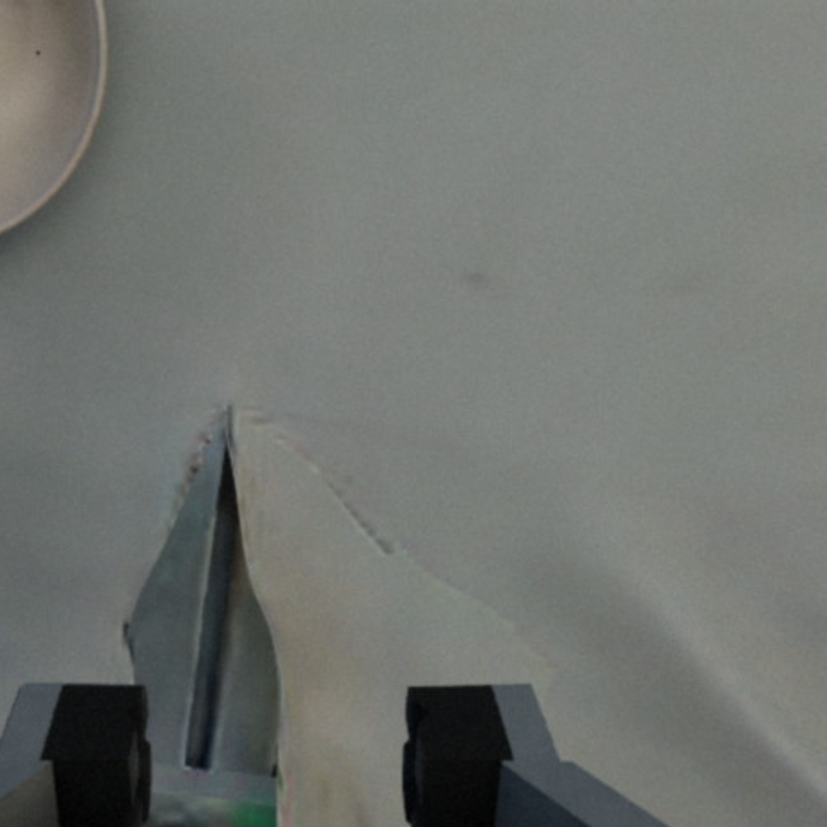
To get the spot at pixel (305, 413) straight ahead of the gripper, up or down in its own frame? down
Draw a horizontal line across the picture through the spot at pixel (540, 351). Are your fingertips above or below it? below
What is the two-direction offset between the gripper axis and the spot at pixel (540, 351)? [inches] right 3.8 in and down 1.6 in
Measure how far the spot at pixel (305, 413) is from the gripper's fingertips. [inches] about 11.7 in
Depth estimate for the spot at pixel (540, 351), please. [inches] about 16.4 in
